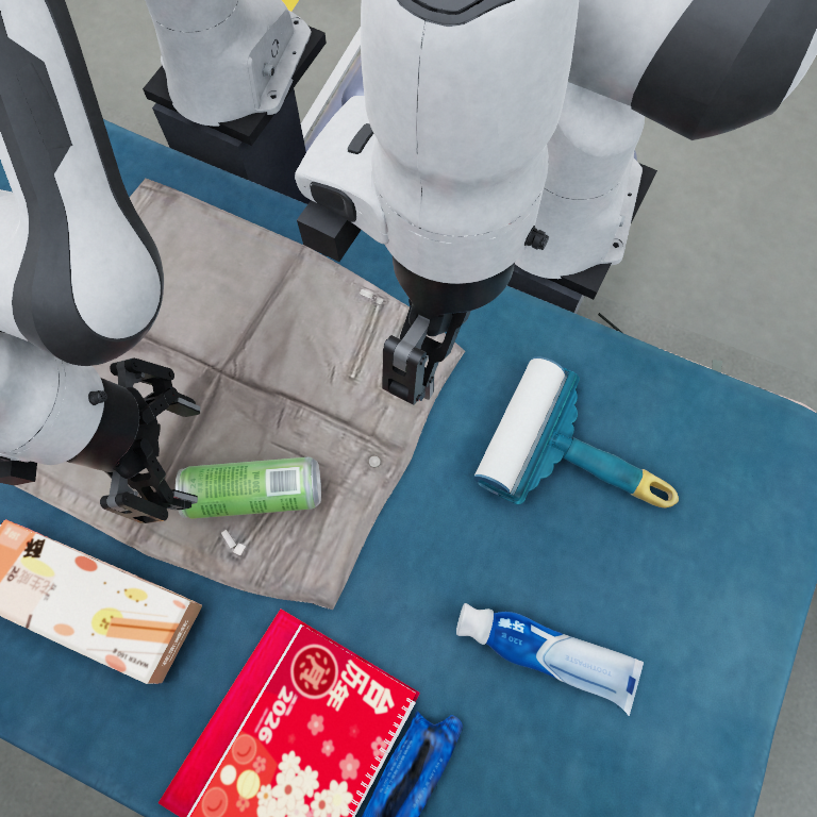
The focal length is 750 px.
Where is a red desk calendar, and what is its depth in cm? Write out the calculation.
Position in the image: (299, 706)
Opposite edges: (219, 706), (366, 794)
Size in pixels = √((366 − 219)² + (794 − 706)²) = 171 px
Physical size ≈ 17.2 cm
Depth = focal length × physical size ÷ size in pixels = 750 × 17.2 ÷ 171 = 75.4 cm
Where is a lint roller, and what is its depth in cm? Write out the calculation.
Position in the image: (545, 450)
Opposite edges: (503, 417), (677, 502)
Size in pixels = √((677 − 503)² + (502 − 417)²) = 194 px
Physical size ≈ 21.3 cm
Depth = focal length × physical size ÷ size in pixels = 750 × 21.3 ÷ 194 = 82.3 cm
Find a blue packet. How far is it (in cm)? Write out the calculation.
Position in the image: (433, 753)
Opposite edges: (390, 757), (438, 781)
Size in pixels = √((438 − 390)² + (781 − 757)²) = 54 px
Physical size ≈ 5.2 cm
Depth = focal length × physical size ÷ size in pixels = 750 × 5.2 ÷ 54 = 72.2 cm
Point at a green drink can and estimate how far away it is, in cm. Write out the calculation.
Position in the image: (273, 481)
Opposite edges: (246, 461), (250, 513)
Size in pixels = √((250 − 246)² + (513 − 461)²) = 52 px
Physical size ≈ 5.6 cm
Depth = focal length × physical size ÷ size in pixels = 750 × 5.6 ÷ 52 = 80.8 cm
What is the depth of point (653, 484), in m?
0.84
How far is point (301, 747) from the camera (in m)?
0.75
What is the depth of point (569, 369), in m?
0.90
